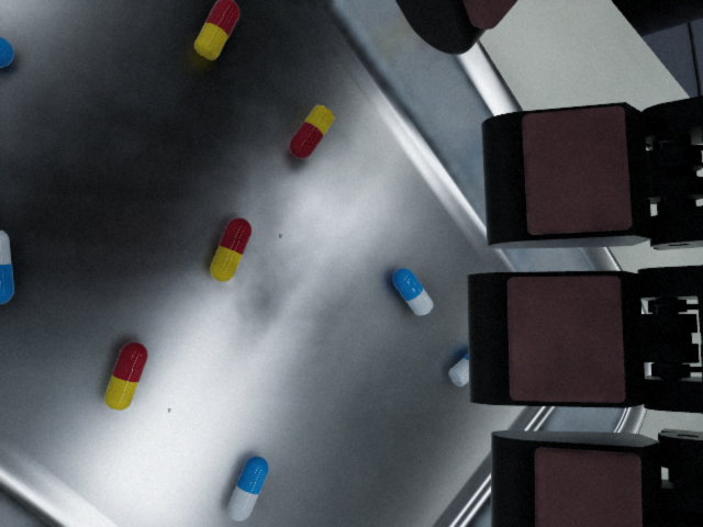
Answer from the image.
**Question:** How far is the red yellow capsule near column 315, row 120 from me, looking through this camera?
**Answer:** Approximately 0.195 m.

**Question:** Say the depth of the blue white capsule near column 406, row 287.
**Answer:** Approximately 0.214 m.

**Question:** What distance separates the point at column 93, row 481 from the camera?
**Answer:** Approximately 0.180 m.

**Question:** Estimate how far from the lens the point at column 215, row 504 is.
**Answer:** Approximately 0.196 m.

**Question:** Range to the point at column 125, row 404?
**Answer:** Approximately 0.175 m.

